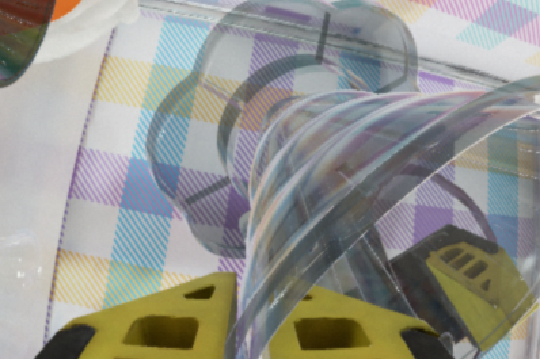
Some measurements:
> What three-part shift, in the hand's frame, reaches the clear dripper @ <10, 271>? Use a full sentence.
Along the gripper's own axes, the clear dripper @ <10, 271> is offset from the fingertips by 7.2 in to the left, 5.8 in down and 5.5 in forward.
